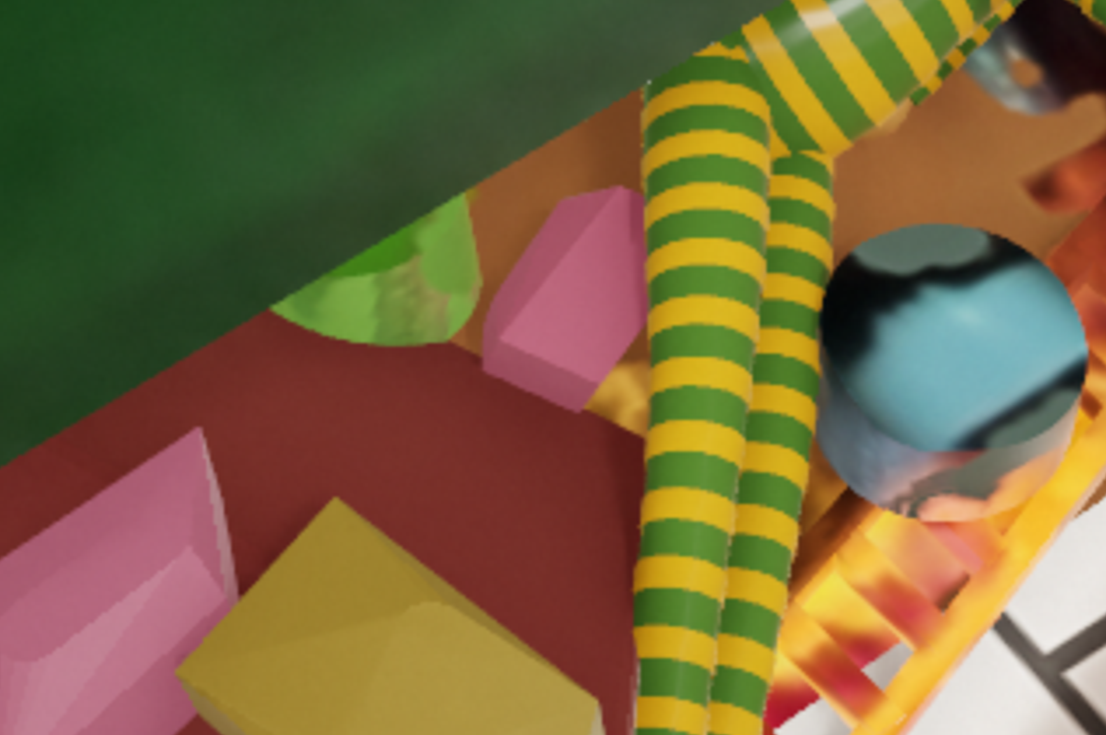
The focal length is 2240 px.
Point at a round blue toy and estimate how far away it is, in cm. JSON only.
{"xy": [981, 418], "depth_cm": 35.4}
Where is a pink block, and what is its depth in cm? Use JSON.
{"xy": [89, 610], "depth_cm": 30.4}
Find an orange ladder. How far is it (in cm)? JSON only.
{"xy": [1104, 435], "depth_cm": 37.6}
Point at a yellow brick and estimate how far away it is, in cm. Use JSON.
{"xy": [344, 659], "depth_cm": 29.9}
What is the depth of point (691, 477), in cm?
34.5
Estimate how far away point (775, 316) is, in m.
0.37
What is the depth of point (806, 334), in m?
0.37
